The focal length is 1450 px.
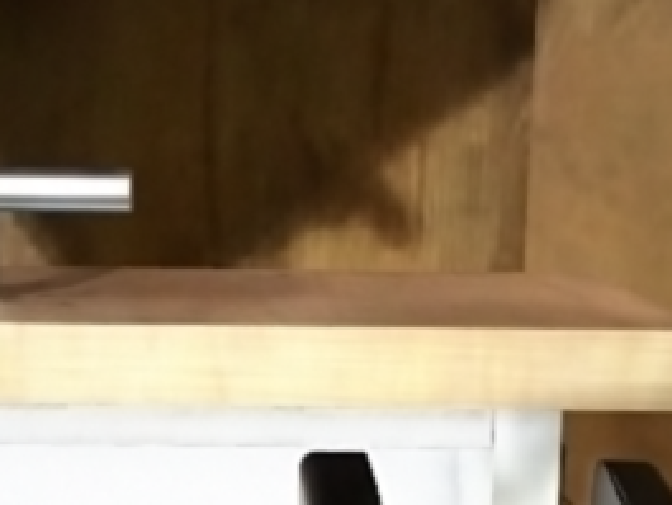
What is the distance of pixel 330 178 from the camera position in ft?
3.678

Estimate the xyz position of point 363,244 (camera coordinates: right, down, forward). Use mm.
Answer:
(21, -6, 1128)

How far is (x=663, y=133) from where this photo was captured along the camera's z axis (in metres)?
0.711

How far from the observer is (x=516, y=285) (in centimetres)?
40.0

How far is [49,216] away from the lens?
110.9 cm

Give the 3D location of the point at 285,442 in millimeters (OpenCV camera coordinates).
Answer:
(-12, 46, 349)

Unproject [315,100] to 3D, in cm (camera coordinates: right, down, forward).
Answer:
(-1.6, -11.6, 111.4)

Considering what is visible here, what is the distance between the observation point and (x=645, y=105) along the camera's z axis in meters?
0.742

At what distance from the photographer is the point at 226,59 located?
1106mm

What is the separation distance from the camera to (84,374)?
31.2 cm

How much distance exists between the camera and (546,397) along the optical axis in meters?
0.320

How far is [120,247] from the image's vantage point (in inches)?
43.91
